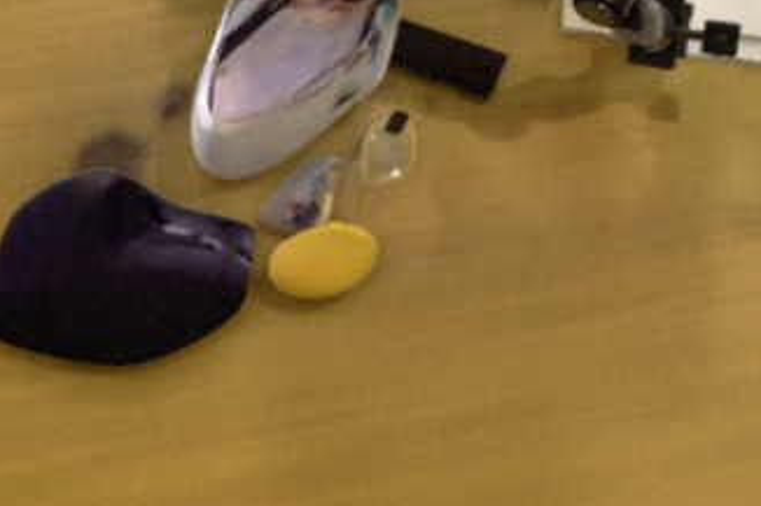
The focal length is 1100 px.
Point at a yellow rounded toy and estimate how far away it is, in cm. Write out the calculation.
Pixel: (299, 264)
Opposite edges: (275, 284), (373, 236)
Size in pixels = √((373 - 275)² + (284 - 236)²) = 109 px
Actual size ≈ 13.2 cm
Depth = focal length × actual size / size in pixels = 1100 × 13.2 / 109 = 133.2 cm
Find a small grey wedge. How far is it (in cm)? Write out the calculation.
Pixel: (299, 206)
Opposite edges: (277, 232), (340, 159)
Size in pixels = √((340 - 277)² + (232 - 159)²) = 96 px
Actual size ≈ 12.5 cm
Depth = focal length × actual size / size in pixels = 1100 × 12.5 / 96 = 143.2 cm
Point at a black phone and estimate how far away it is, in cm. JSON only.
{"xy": [479, 73], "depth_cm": 148.6}
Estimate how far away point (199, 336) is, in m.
1.284
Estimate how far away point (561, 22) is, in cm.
153.9
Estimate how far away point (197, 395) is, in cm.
127.2
